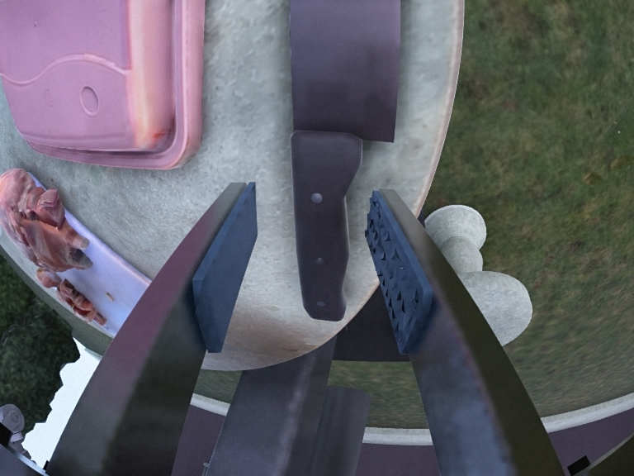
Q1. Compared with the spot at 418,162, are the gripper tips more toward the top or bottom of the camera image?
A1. The gripper tips are closer to the bottom edge than the spot at 418,162.

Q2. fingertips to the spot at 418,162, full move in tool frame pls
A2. 0.038 m right, 0.016 m up and 0.008 m forward in the hand's frame.

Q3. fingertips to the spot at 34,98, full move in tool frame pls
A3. 0.144 m left, 0.061 m up and 0.020 m forward in the hand's frame.

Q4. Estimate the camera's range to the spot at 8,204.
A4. It's about 0.135 m away.

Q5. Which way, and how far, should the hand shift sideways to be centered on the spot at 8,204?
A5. Just about 0.248 m left.

